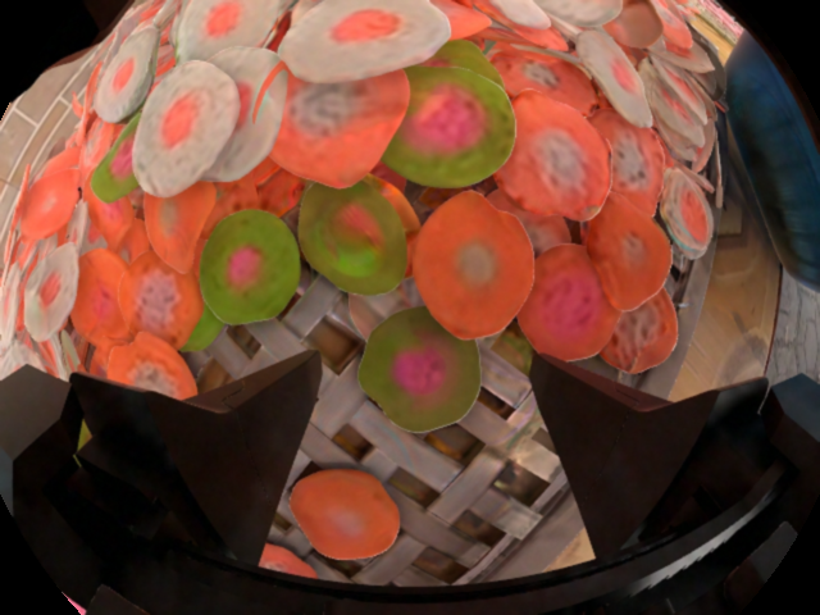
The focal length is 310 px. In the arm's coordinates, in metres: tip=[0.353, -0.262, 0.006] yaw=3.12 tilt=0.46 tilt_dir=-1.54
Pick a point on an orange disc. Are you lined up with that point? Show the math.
Orange disc: pixel (552, 313)
Spot straight below the gripper: (424, 363)
Error right in the image ≈ 0.065 m
Error up in the image ≈ 0.025 m
Image right, in the arm's axes = (cos(yaw), sin(yaw)) = (cos(3.12), sin(3.12)) = (-1.000, 0.022)
Image up, in the arm's axes = (-sin(yaw), cos(yaw)) = (-0.022, -1.000)
Move = error right × image right + error up × image up = 0.065 × (-1.000, 0.022) + 0.025 × (-0.022, -1.000) = (-0.066, -0.024) m
New position = tip + move = (0.353, -0.262) + (-0.066, -0.024) = (0.287, -0.286) m
Length of the move = √((-0.066)² + (-0.024)²) = 0.070 m
Lined up (within 0.02 m)? 0.070 ≥ 0.02, so no
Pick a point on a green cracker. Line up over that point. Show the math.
Green cracker: pixel (404, 363)
Spot straight below the gripper: (424, 363)
Error right in the image ≈ -0.010 m
Error up in the image ≈ 0.000 m
Image right, in the arm's axes = (cos(yaw), sin(yaw)) = (cos(3.12), sin(3.12)) = (-1.000, 0.022)
Image up, in the arm's axes = (-sin(yaw), cos(yaw)) = (-0.022, -1.000)
Move = error right × image right + error up × image up = -0.010 × (-1.000, 0.022) + 0.000 × (-0.022, -1.000) = (0.010, 0.000) m
New position = tip + move = (0.353, -0.262) + (0.010, 0.000) = (0.363, -0.262) m
Length of the move = √(0.010² + 0.000²) = 0.010 m
Lined up already (within 0.02 m)? 0.010 < 0.02, so yes
